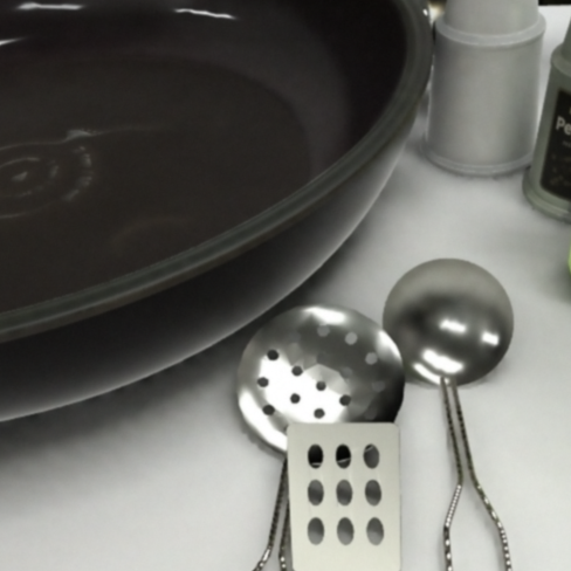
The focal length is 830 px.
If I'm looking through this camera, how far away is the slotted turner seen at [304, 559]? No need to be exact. 8in from the camera.
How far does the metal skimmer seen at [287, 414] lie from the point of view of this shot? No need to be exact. It's 9in away.
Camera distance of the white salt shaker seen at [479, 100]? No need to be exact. Roughly 12in from the viewpoint.
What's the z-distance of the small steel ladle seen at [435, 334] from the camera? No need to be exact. 9in.
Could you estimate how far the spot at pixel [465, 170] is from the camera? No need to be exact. It's roughly 12in from the lens.
